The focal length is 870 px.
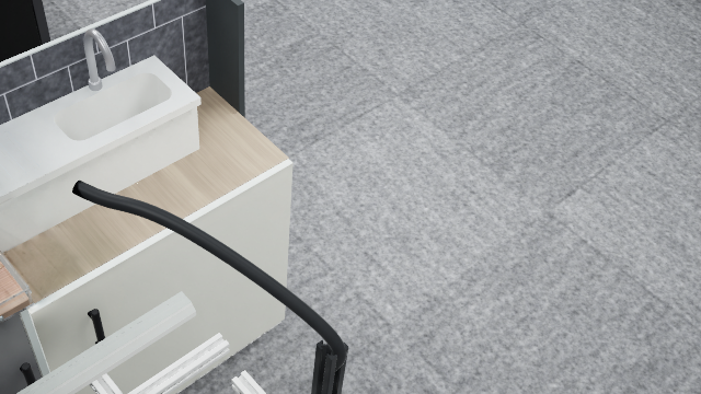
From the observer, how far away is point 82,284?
3.940 feet

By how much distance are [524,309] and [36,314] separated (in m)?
1.028

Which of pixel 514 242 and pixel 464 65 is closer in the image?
pixel 514 242

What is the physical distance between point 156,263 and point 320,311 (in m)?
0.554

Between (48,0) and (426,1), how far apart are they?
41.42 inches

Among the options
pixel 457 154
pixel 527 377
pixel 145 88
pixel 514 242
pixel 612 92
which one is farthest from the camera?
pixel 612 92

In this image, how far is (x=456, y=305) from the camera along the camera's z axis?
1.817 m

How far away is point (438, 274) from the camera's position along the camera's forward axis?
1867 millimetres

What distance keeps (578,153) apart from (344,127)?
1.914ft

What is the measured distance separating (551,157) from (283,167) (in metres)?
0.968

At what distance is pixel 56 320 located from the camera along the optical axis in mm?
1209

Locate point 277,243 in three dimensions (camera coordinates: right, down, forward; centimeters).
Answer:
(-12.7, 8.1, 151.4)

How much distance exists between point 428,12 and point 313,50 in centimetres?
38.2

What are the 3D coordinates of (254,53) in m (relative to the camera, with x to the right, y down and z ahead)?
(-0.253, -0.381, 2.295)

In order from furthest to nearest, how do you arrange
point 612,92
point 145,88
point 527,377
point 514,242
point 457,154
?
1. point 612,92
2. point 457,154
3. point 514,242
4. point 527,377
5. point 145,88

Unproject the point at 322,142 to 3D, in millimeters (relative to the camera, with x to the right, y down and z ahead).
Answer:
(-67, -131, 2098)

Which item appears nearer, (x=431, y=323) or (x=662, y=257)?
(x=431, y=323)

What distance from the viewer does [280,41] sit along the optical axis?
2.337 m

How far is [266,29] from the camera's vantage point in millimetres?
2366

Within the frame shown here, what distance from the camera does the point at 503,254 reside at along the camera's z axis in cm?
191.9

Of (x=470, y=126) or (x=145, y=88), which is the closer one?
(x=145, y=88)

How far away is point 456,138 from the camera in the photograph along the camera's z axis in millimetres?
2148

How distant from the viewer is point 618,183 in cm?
209.4
